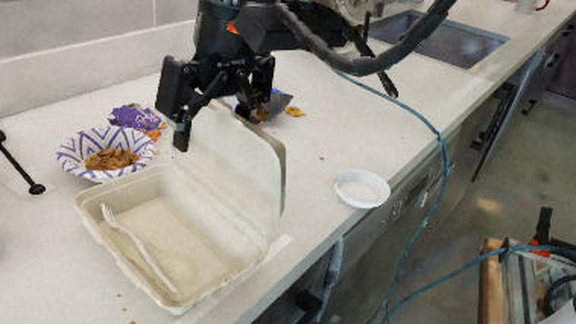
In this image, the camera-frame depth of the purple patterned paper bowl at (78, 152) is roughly 26.6 inches.
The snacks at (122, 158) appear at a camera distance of 26.6 inches.
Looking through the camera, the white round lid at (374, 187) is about 29.3 inches away.
